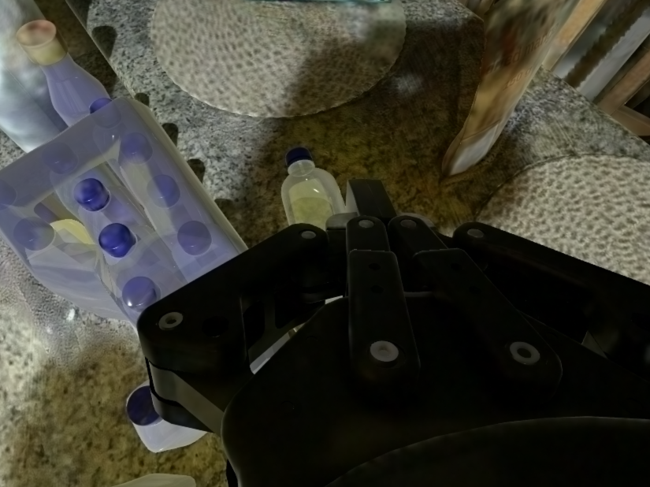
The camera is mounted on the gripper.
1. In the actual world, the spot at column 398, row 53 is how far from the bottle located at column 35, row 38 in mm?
452
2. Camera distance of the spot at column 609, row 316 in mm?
95
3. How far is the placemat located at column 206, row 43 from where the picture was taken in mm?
563
